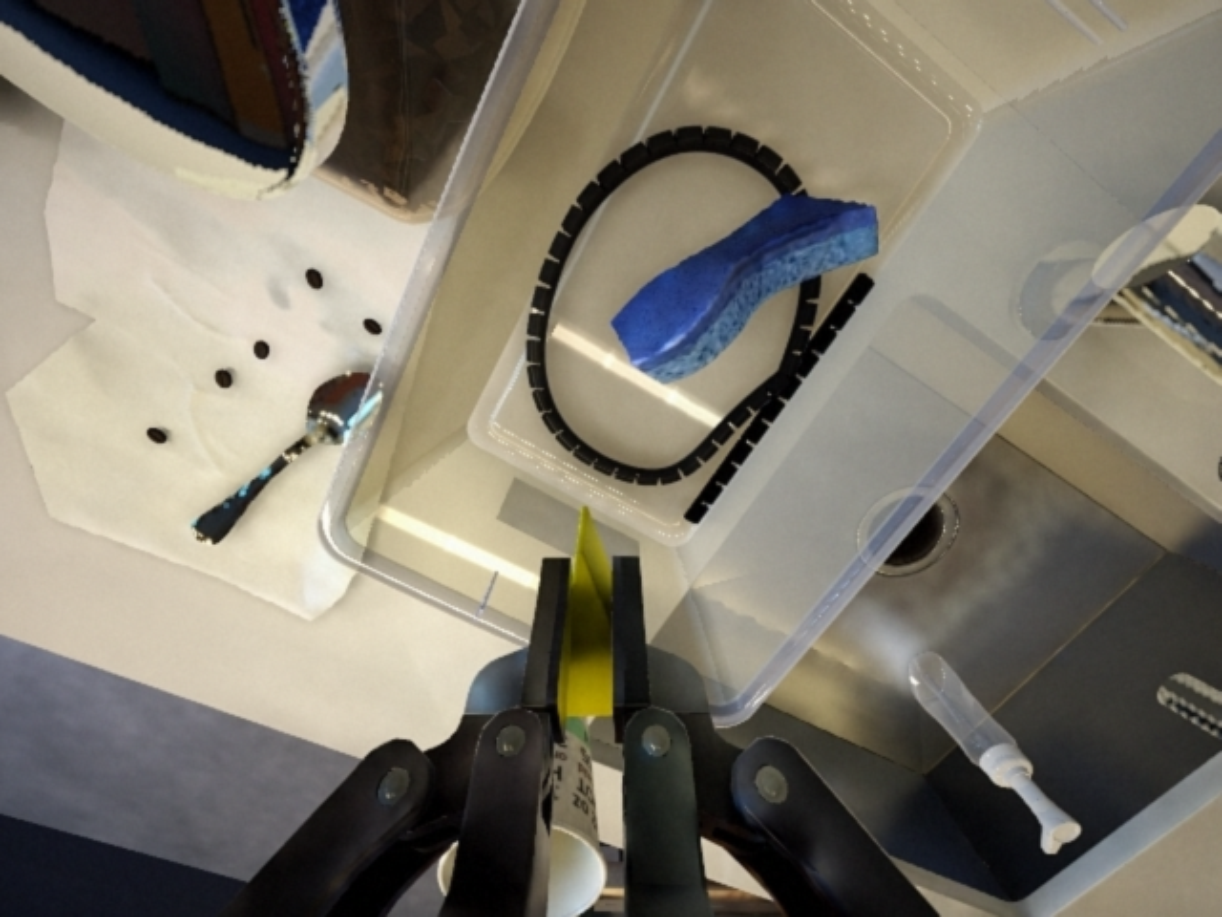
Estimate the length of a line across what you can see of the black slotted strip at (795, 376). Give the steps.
Real size ≈ 16.7 cm
Endpoints: (690, 521), (868, 276)
Apparent size = √((868 − 690)² + (521 − 276)²) = 303 px
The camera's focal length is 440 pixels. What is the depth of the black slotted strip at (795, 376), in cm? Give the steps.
Distance from the camera = focal length × real size / apparent size = 440 × 16.7 / 303 = 24.3 cm
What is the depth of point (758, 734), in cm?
50.9
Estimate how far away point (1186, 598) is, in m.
0.482
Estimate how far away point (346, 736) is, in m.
0.346
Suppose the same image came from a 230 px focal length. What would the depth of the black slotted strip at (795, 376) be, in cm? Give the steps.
Distance from the camera = focal length × real size / apparent size = 230 × 16.7 / 303 = 12.7 cm
